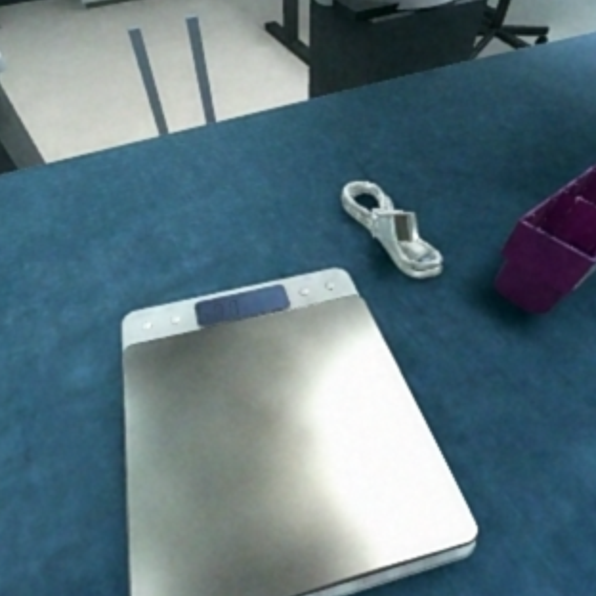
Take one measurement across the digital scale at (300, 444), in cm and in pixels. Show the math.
Real span ≈ 9.9 cm
Edges: (126, 489), (414, 398)
Span in the image = √((414 - 126)² + (489 - 398)²) = 302 px
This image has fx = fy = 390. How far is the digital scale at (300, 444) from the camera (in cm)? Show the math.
Distance from the camera = focal length · real span / span in the image = 390 · 9.9 / 302 = 12.8 cm
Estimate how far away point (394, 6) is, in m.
0.38
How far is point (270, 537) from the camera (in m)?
0.11
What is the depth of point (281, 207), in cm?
22.2
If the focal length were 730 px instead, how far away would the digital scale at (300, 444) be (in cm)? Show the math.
Distance from the camera = focal length · real span / span in the image = 730 · 9.9 / 302 = 23.9 cm
